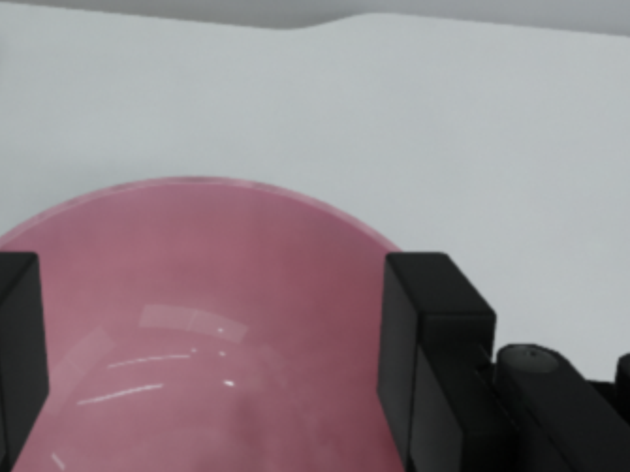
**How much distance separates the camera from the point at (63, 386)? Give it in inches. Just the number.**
9.1

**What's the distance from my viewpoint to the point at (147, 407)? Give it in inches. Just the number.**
9.6

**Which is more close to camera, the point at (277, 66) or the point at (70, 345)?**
point at (70, 345)

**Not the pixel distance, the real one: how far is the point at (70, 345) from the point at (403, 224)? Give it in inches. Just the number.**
5.7

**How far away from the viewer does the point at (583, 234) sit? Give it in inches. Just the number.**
12.7

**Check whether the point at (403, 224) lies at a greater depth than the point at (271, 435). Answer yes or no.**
yes

